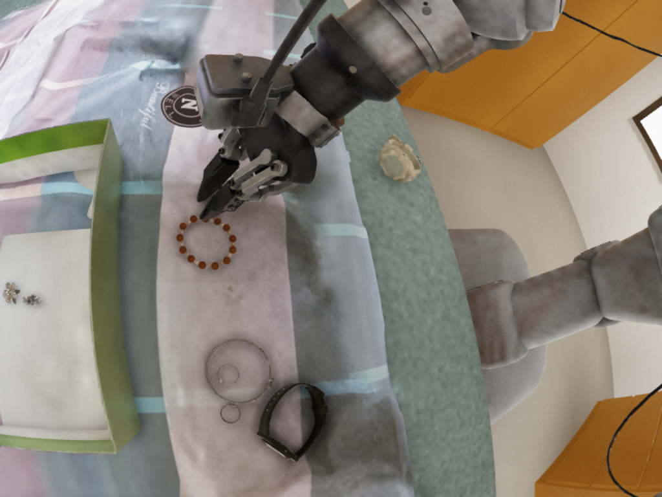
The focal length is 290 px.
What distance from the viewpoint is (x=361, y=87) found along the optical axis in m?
0.146

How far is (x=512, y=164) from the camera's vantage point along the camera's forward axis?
62.79 inches

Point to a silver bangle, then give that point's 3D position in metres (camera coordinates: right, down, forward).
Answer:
[269, 382], at (-0.055, 0.120, 0.237)

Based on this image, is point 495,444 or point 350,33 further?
point 495,444

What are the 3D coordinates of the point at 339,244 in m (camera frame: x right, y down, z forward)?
(0.009, -0.005, 0.319)

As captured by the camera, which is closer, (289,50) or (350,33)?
(289,50)

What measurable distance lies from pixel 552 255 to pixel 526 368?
113.6cm

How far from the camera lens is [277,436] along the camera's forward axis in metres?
0.221

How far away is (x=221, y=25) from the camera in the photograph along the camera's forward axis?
0.387 m

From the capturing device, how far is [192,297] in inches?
9.61

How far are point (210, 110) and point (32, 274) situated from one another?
257 mm

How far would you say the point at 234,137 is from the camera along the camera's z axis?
0.208 metres

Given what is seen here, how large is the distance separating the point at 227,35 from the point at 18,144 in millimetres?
370

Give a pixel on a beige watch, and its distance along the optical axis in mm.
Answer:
(406, 164), 363 mm

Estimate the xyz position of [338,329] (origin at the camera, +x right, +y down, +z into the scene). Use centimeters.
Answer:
(0.7, 8.2, 28.6)

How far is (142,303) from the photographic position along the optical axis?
22.4 centimetres

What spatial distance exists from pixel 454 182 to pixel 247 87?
50.50 inches

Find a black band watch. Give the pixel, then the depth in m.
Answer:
[264,435], 0.203 m

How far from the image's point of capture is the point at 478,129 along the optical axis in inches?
61.17

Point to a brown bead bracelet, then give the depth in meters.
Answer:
(232, 248), 0.266 meters

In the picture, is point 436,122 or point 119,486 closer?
point 119,486
